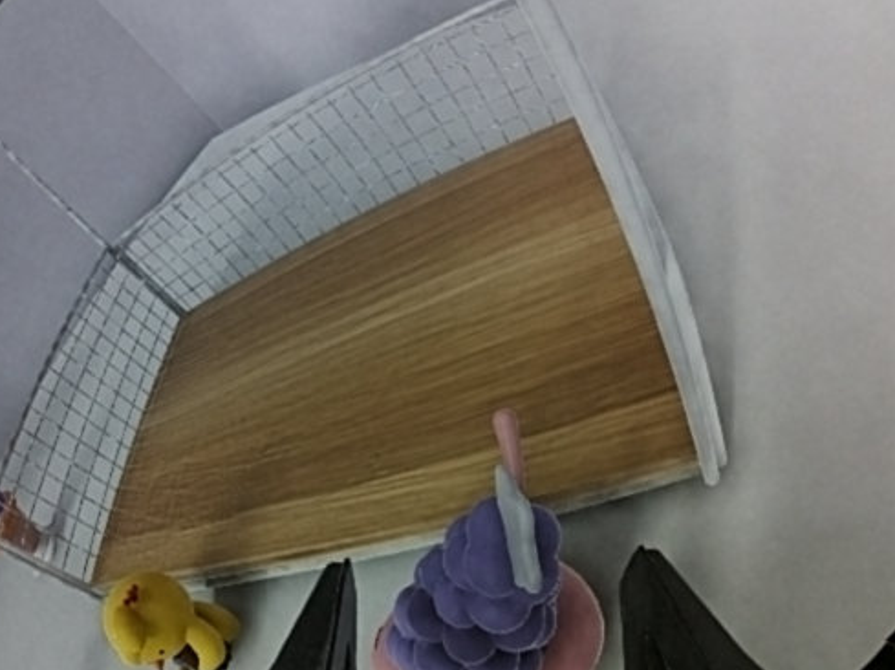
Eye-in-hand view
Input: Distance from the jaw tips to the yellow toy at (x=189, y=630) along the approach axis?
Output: 3.3 cm
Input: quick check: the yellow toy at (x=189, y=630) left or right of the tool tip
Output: left
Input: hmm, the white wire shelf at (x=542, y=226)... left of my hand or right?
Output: right
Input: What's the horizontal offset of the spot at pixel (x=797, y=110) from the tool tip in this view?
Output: 14.9 cm right
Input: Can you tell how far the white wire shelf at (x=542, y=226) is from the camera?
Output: 22.2 cm
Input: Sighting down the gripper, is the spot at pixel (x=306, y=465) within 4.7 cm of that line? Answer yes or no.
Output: no
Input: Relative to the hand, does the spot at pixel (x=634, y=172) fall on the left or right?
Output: right
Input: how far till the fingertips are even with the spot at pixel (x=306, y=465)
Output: 9.3 cm
